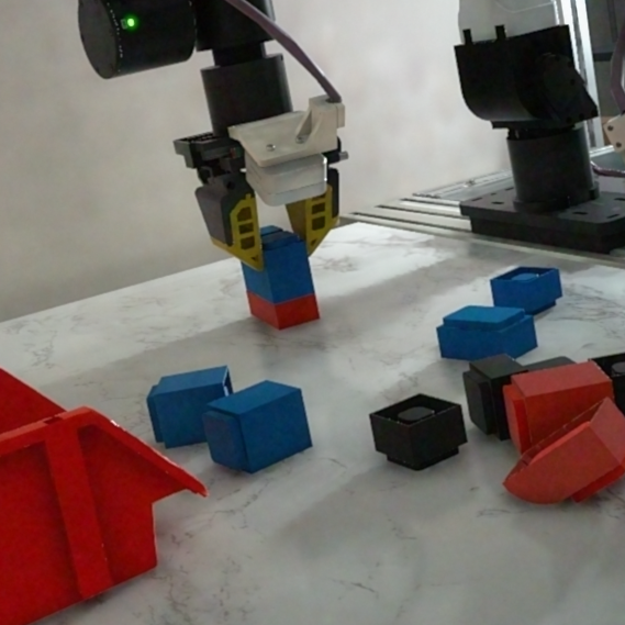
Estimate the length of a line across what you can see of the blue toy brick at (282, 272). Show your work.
Actual size ≈ 5.0 cm
Edges: (275, 233), (288, 300)
Apparent size = √((288 - 275)² + (300 - 233)²) = 68 px
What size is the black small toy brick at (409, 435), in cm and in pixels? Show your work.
Actual size ≈ 4.5 cm
Edges: (375, 450), (463, 414)
Apparent size = √((463 - 375)² + (450 - 414)²) = 95 px
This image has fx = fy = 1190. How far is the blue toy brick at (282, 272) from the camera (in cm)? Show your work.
Distance = focal length · actual size / apparent size = 1190 · 5.0 / 68 = 87.5 cm
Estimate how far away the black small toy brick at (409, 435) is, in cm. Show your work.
Distance = focal length · actual size / apparent size = 1190 · 4.5 / 95 = 56.4 cm
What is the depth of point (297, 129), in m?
0.744
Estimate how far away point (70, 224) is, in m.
1.121
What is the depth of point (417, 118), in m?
1.263
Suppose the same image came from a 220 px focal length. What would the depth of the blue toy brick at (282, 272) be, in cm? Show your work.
Distance = focal length · actual size / apparent size = 220 · 5.0 / 68 = 16.2 cm
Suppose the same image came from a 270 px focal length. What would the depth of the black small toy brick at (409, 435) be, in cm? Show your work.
Distance = focal length · actual size / apparent size = 270 · 4.5 / 95 = 12.8 cm
